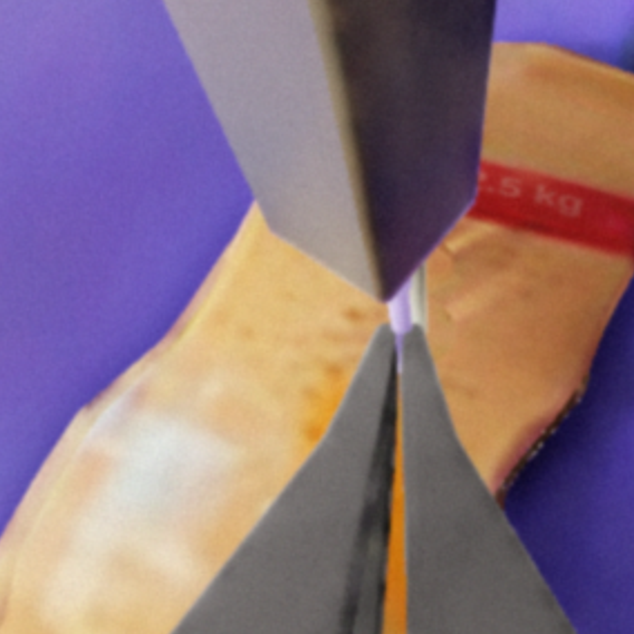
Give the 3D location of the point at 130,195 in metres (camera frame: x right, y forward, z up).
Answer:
(-0.058, 0.215, 0.041)

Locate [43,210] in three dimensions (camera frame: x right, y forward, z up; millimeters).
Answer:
(-84, 217, 36)

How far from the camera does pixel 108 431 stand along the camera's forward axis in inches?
6.39

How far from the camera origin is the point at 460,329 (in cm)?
15.5

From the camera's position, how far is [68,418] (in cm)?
18.3

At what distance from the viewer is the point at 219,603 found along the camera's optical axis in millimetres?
70

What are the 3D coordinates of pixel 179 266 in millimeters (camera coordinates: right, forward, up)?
(-39, 199, 17)

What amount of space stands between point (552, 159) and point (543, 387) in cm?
7.4

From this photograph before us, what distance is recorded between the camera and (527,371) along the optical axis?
14.7 centimetres

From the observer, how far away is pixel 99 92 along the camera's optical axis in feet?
0.786

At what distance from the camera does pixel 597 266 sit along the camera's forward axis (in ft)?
0.505

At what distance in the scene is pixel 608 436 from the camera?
0.507ft

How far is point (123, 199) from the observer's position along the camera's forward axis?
21.4 cm
